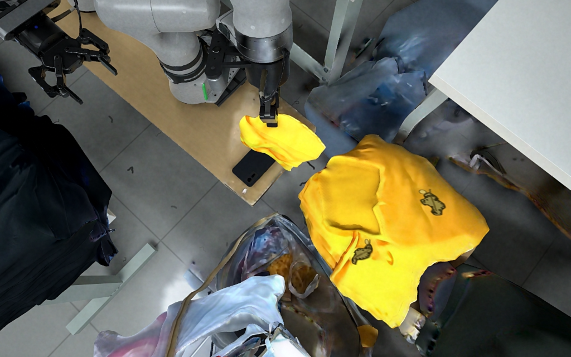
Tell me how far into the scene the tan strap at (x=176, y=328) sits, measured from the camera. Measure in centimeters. Approximately 79.8 cm
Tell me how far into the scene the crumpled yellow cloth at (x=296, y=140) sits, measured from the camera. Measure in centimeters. Approximately 78.4 cm
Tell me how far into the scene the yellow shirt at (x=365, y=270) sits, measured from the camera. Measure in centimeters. Approximately 97.5 cm
